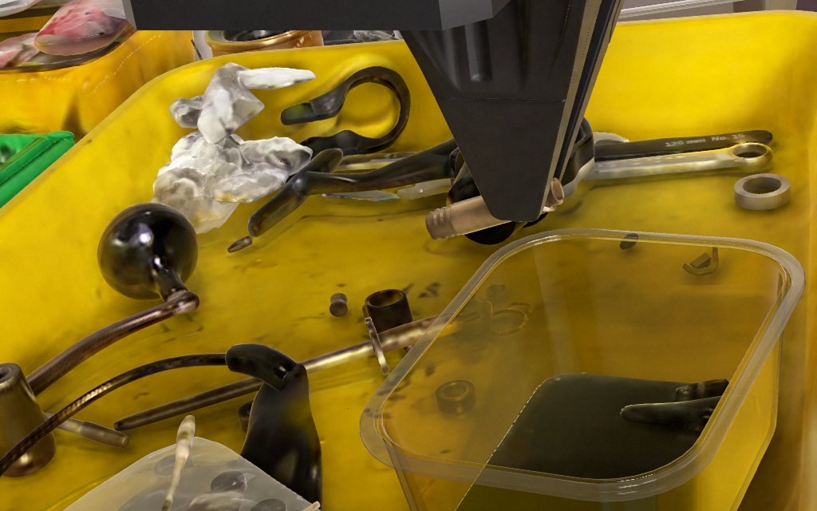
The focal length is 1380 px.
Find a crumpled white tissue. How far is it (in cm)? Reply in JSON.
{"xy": [210, 186], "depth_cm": 50.3}
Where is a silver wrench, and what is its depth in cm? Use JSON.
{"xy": [622, 170], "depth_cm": 49.8}
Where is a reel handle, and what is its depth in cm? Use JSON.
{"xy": [134, 267], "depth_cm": 46.1}
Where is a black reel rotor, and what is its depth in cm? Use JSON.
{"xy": [289, 460], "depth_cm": 33.6}
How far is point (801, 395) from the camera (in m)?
0.361
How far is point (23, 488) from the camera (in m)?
0.392
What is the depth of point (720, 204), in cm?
47.2
